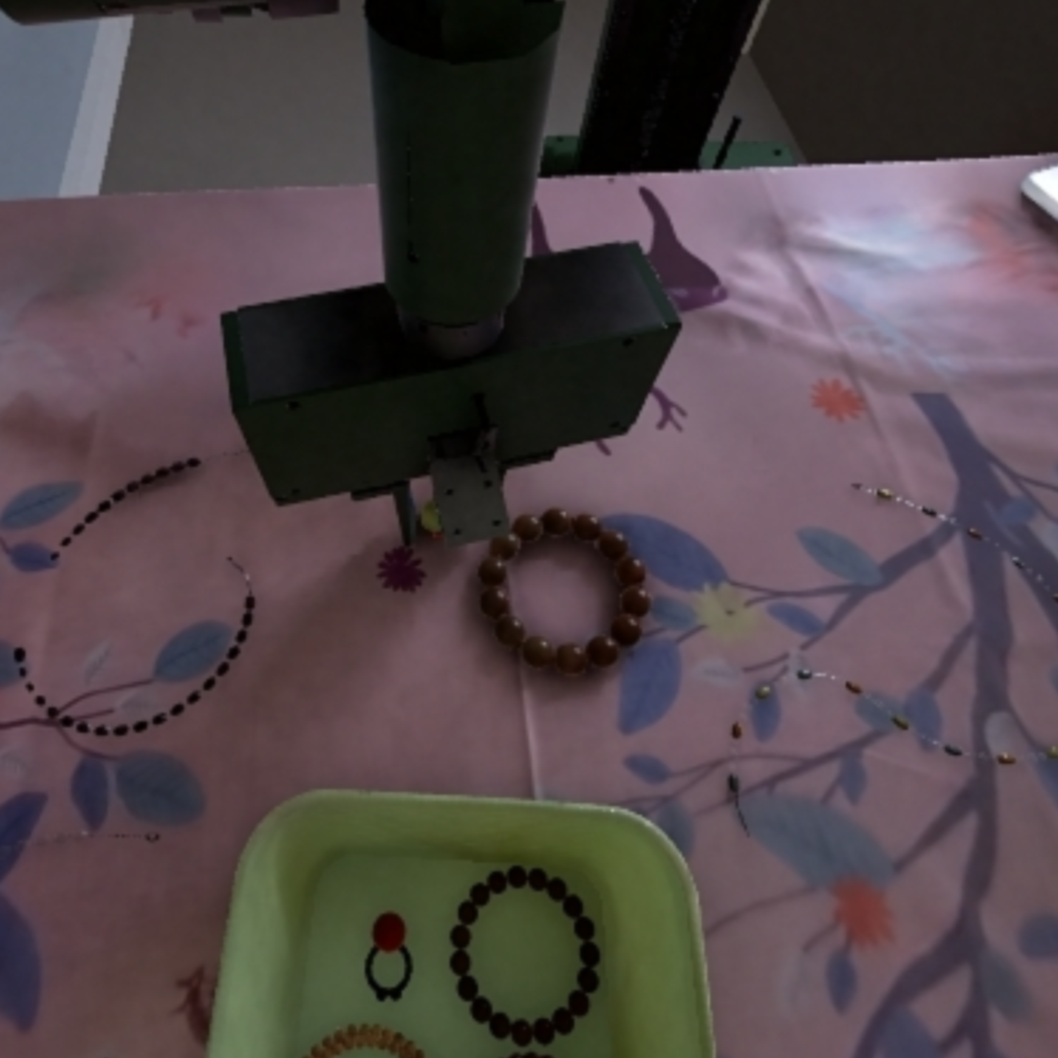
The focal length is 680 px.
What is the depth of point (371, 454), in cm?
25.8
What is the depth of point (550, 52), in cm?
14.5
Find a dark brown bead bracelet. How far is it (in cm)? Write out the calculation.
Location: (586, 957)
Edges: (449, 956), (599, 956)
Apparent size = 599 - 449 = 150 px
Real size ~ 6.2 cm
Depth = focal length * real size / apparent size = 680 * 6.2 / 150 = 28.1 cm
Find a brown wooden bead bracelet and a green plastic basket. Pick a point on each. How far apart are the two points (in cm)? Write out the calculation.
Brown wooden bead bracelet: at (524, 530), depth ~ 37.0 cm
Green plastic basket: at (318, 872), depth ~ 30.2 cm
Difference in the image plane ~ 17.8 cm
Depth difference = 37.0 - 30.2 = 6.8 cm
Straight-line distance = sqrt(difference in the image plane**2 + depth difference**2) = sqrt(17.8**2 + 6.8**2) = 19.1 cm
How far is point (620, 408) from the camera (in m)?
0.274
